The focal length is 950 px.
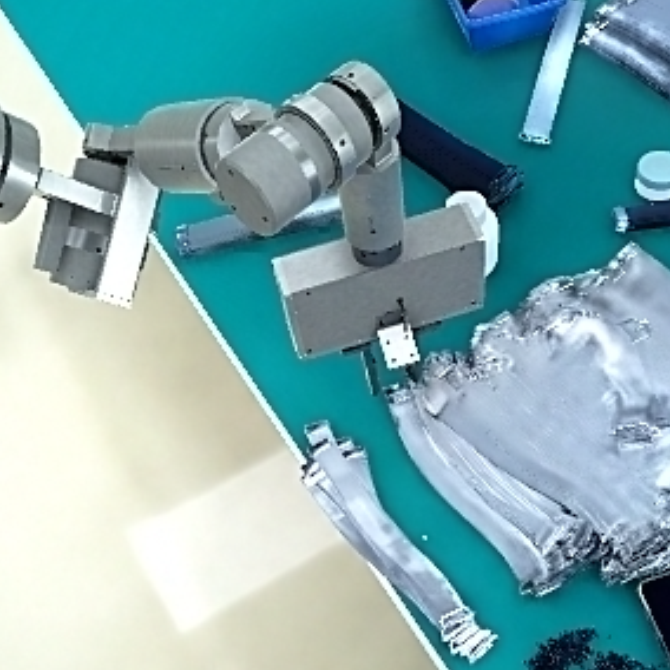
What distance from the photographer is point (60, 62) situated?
53.32 inches

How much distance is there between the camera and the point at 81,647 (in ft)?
5.36

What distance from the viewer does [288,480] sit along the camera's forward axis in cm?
180.0

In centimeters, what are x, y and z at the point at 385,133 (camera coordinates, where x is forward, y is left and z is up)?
(65.5, -3.3, 12.9)

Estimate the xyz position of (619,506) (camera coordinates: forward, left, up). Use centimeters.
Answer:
(79.9, -24.2, -14.6)

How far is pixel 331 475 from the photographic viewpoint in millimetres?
885

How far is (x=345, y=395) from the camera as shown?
0.96 metres

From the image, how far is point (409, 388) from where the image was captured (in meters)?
0.95

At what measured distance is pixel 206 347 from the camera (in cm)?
202.7

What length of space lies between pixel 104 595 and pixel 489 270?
103.9cm

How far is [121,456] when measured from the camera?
1880 millimetres

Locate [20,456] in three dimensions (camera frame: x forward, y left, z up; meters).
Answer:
(1.909, 0.635, -0.248)

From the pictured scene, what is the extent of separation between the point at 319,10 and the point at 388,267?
27.80 inches

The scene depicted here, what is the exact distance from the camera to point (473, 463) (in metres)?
0.87

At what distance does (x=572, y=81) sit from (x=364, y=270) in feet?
1.89
